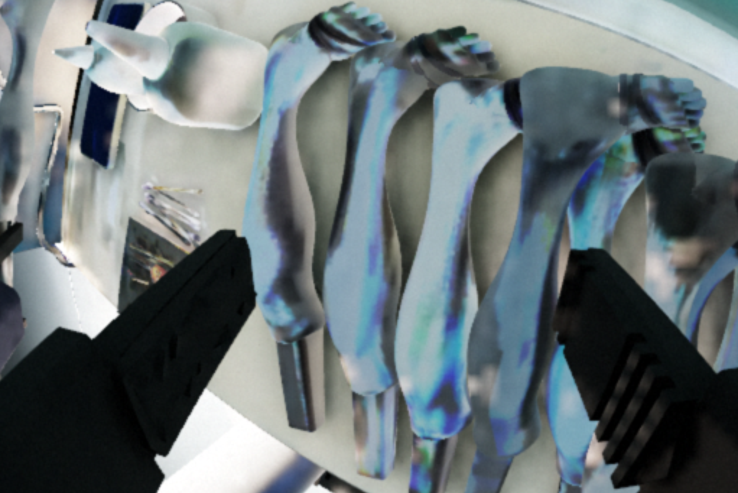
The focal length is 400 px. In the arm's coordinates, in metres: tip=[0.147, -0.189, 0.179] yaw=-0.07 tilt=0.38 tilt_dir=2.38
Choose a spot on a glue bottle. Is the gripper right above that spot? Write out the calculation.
Glue bottle: at (211, 83)
Where the gripper would land: (497, 212)
Error right in the picture ≈ -0.144 m
Error up in the picture ≈ 0.064 m
Picture right, in the arm's axes = (cos(yaw), sin(yaw)) = (cos(-0.07), sin(-0.07)) = (0.998, -0.070)
Picture up, in the arm's axes = (-sin(yaw), cos(yaw)) = (0.070, 0.998)
Move = error right × picture right + error up × picture up = -0.144 × (0.998, -0.070) + 0.064 × (0.070, 0.998) = (-0.139, 0.074) m
New position = tip + move = (0.147, -0.189) + (-0.139, 0.074) = (0.008, -0.115) m
Length of the move = √((-0.139)² + 0.074²) = 0.157 m
Lined up (within 0.02 m)? 0.157 ≥ 0.02, so no
